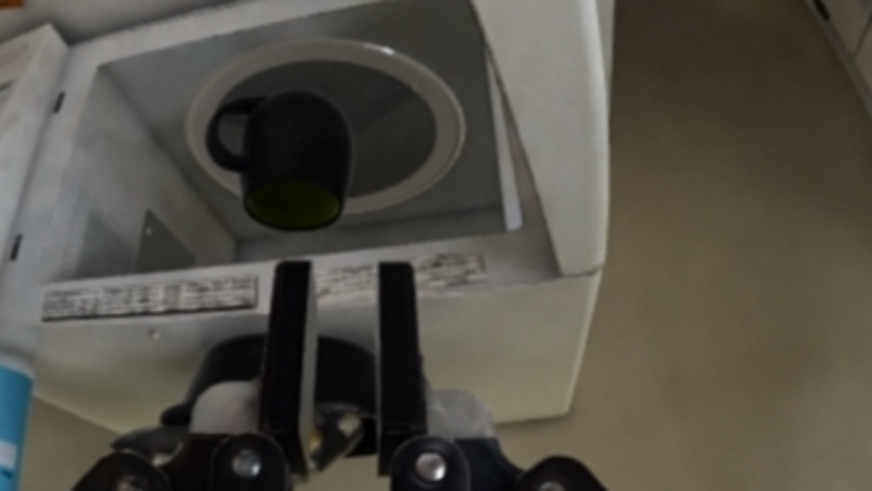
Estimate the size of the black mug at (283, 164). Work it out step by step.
True span ≈ 12.7 cm
Edges: (270, 95), (296, 233)
Span in pixels = sqrt((296 - 270)^2 + (233 - 95)^2) = 140 px
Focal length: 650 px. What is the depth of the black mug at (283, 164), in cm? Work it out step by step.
Depth = focal length * true span / span in pixels = 650 * 12.7 / 140 = 59.0 cm
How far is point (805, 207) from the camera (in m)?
0.67
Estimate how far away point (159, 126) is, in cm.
63.5
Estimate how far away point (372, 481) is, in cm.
65.0
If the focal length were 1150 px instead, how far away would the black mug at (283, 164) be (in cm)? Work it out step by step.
Depth = focal length * true span / span in pixels = 1150 * 12.7 / 140 = 104.3 cm
